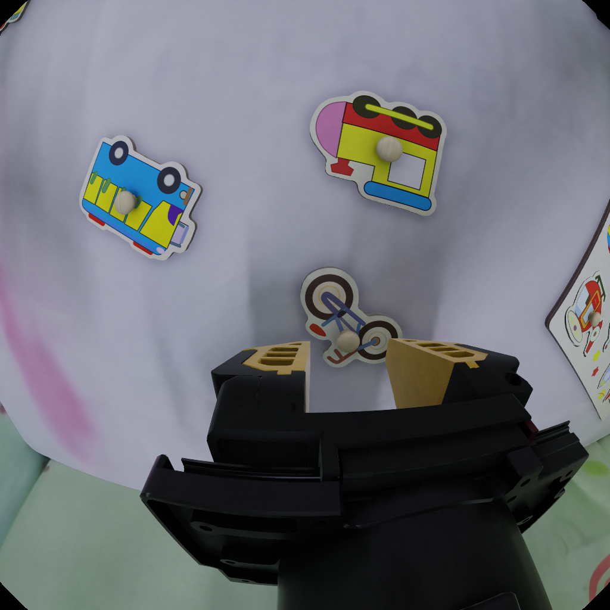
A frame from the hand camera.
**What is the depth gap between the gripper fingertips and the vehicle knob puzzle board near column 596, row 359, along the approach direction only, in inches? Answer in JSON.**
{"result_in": 0.8}

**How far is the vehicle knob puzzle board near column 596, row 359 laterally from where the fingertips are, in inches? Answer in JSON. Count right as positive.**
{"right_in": 10.5}

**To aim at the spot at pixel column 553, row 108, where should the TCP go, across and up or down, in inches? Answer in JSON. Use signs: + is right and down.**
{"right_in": 5.6, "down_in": -6.2}

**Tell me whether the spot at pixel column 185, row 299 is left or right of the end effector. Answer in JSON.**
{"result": "left"}

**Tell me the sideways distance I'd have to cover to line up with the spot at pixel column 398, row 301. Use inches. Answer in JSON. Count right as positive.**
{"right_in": 1.2}

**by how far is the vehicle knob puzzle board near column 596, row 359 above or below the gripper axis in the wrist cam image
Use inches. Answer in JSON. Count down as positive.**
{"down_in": 1.6}

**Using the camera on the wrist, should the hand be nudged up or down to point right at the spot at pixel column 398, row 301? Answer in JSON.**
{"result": "up"}

